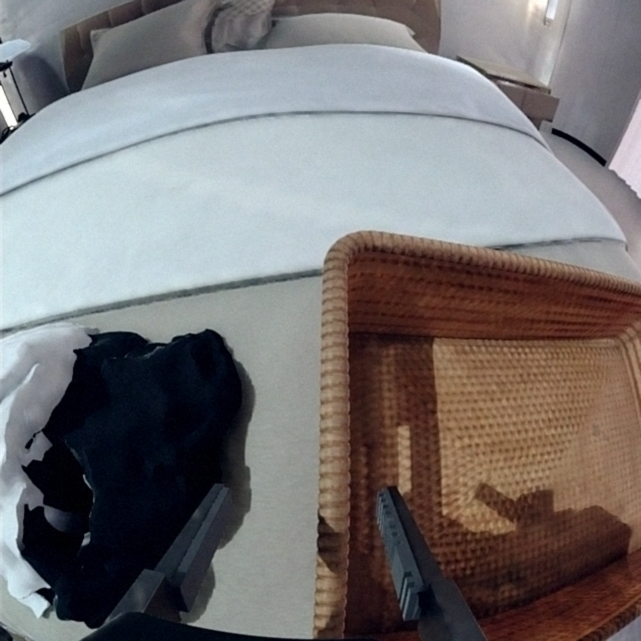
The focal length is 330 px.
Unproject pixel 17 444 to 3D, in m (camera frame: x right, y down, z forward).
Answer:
(-0.216, 0.088, 0.154)

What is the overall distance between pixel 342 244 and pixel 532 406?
0.240 meters

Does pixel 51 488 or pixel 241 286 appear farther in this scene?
pixel 241 286

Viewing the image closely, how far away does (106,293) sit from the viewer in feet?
1.077

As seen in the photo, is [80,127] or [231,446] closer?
[231,446]

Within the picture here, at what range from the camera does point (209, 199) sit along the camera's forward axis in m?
0.408

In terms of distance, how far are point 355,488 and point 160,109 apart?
0.829 metres

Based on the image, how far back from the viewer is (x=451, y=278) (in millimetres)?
229

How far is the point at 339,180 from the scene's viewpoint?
43.0cm

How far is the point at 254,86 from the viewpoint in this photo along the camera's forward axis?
24.94 inches

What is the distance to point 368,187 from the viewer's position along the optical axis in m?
0.422

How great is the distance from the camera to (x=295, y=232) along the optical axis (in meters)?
0.372

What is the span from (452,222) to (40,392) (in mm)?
466

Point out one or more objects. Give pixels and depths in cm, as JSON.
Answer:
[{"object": "black clothes", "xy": [128, 500], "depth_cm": 17.3}]

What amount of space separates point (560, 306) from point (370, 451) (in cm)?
21.4

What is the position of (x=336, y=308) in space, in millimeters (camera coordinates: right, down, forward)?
(8, -6, 175)

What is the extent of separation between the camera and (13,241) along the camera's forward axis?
0.403m
